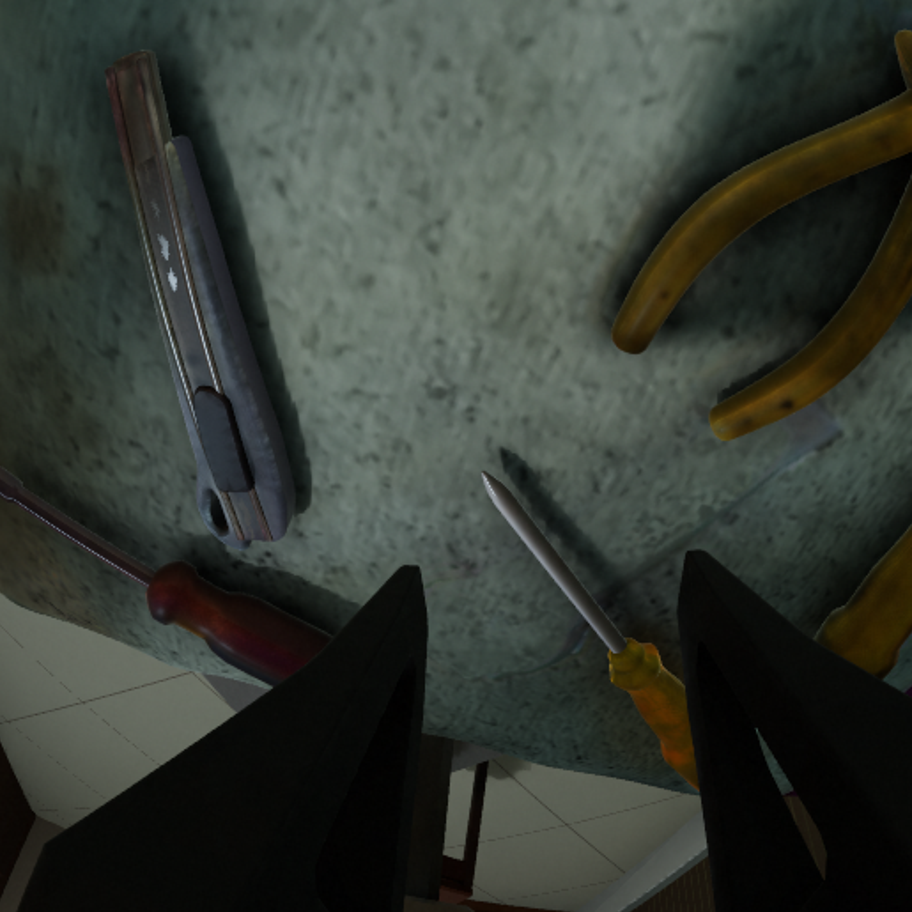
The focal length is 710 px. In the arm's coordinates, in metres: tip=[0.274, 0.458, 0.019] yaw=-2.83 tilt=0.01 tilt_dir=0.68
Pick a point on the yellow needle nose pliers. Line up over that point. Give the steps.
Yellow needle nose pliers: pixel (808, 165)
Spot straight below the gripper: (545, 406)
Offset right in the picture: about 0.051 m
Offset up in the picture: about 0.059 m
Picture right, in the arm's axes = (cos(yaw), sin(yaw)) = (cos(-2.83), sin(-2.83)) = (-0.952, -0.307)
Picture up, in the arm's axes = (-sin(yaw), cos(yaw)) = (0.307, -0.952)
Move = offset right * picture right + offset up * picture up = 0.051 * (-0.952, -0.307) + 0.059 * (0.307, -0.952) = (-0.030, -0.072) m
New position = tip + move = (0.274, 0.458) + (-0.030, -0.072) = (0.244, 0.386) m
Length of the move = sqrt((-0.030)^2 + (-0.072)^2) = 0.078 m
Already lined up (within 0.02 m)? 0.078 >= 0.02, so no
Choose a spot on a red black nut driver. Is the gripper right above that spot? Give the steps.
Red black nut driver: pixel (250, 638)
Spot straight below the gripper: (545, 406)
Offset right in the picture: about -0.082 m
Offset up in the picture: about -0.063 m
Picture right, in the arm's axes = (cos(yaw), sin(yaw)) = (cos(-2.83), sin(-2.83)) = (-0.952, -0.307)
Picture up, in the arm's axes = (-sin(yaw), cos(yaw)) = (0.307, -0.952)
Move = offset right * picture right + offset up * picture up = -0.082 * (-0.952, -0.307) + (-0.063) * (0.307, -0.952) = (0.059, 0.085) m
New position = tip + move = (0.274, 0.458) + (0.059, 0.085) = (0.333, 0.543) m
Length of the move = sqrt(0.059^2 + 0.085^2) = 0.103 m
Lined up (within 0.02 m)? 0.103 >= 0.02, so no
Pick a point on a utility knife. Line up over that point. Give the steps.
Utility knife: pixel (202, 319)
Spot straight below the gripper: (545, 406)
Offset right in the picture: about -0.074 m
Offset up in the picture: about 0.029 m
Picture right, in the arm's axes = (cos(yaw), sin(yaw)) = (cos(-2.83), sin(-2.83)) = (-0.952, -0.307)
Picture up, in the arm's axes = (-sin(yaw), cos(yaw)) = (0.307, -0.952)
Move = offset right * picture right + offset up * picture up = -0.074 * (-0.952, -0.307) + 0.029 * (0.307, -0.952) = (0.079, -0.005) m
New position = tip + move = (0.274, 0.458) + (0.079, -0.005) = (0.353, 0.453) m
Length of the move = sqrt(0.079^2 + (-0.005)^2) = 0.079 m
Already lined up (within 0.02 m)? 0.079 >= 0.02, so no
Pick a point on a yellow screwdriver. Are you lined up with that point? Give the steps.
Yellow screwdriver: pixel (663, 707)
Spot straight below the gripper: (545, 406)
Offset right in the picture: about 0.035 m
Offset up in the picture: about -0.094 m
Picture right, in the arm's axes = (cos(yaw), sin(yaw)) = (cos(-2.83), sin(-2.83)) = (-0.952, -0.307)
Picture up, in the arm's axes = (-sin(yaw), cos(yaw)) = (0.307, -0.952)
Move = offset right * picture right + offset up * picture up = 0.035 * (-0.952, -0.307) + (-0.094) * (0.307, -0.952) = (-0.062, 0.079) m
New position = tip + move = (0.274, 0.458) + (-0.062, 0.079) = (0.212, 0.537) m
Length of the move = sqrt((-0.062)^2 + 0.079^2) = 0.100 m
Lined up (within 0.02 m)? 0.100 >= 0.02, so no
